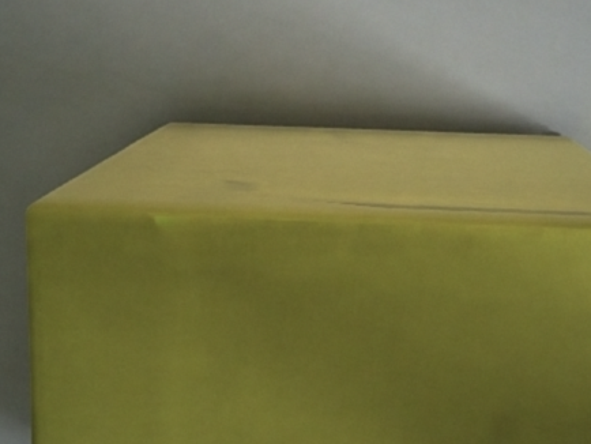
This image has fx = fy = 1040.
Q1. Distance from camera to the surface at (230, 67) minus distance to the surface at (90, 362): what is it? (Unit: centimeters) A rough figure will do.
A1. 6 cm

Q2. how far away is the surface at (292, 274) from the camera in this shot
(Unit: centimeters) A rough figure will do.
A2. 9 cm

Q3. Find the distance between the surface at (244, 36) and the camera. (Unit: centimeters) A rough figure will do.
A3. 15 cm

